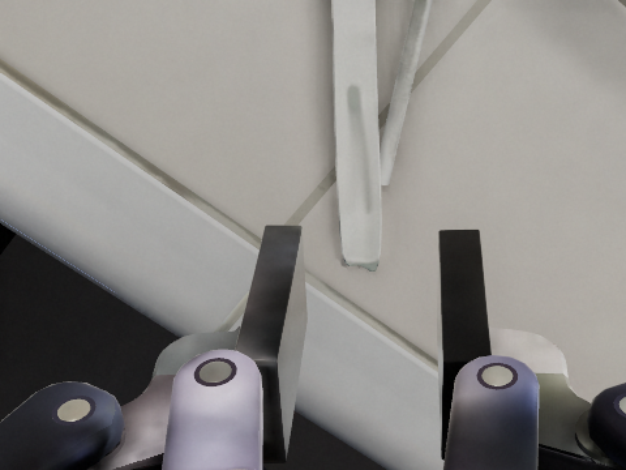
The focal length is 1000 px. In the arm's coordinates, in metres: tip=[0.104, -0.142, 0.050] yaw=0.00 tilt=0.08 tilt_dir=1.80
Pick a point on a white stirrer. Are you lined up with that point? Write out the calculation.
White stirrer: at (390, 148)
Spot straight below the gripper: (386, 144)
Gap right in the picture: about 0.001 m
Gap up in the picture: about -0.001 m
Picture right, in the arm's axes = (cos(yaw), sin(yaw)) = (cos(0.00), sin(0.00)) = (1.000, 0.000)
Picture up, in the arm's axes = (-sin(yaw), cos(yaw)) = (0.000, 1.000)
Move = gap right * picture right + gap up * picture up = 0.001 * (1.000, 0.000) + (-0.001) * (0.000, 1.000) = (0.001, -0.001) m
Target = tip + move = (0.104, -0.142) + (0.001, -0.001) = (0.105, -0.143) m
Length of the move = sqrt(0.001^2 + (-0.001)^2) = 0.001 m
Lined up (within 0.02 m)? 0.001 < 0.02, so yes
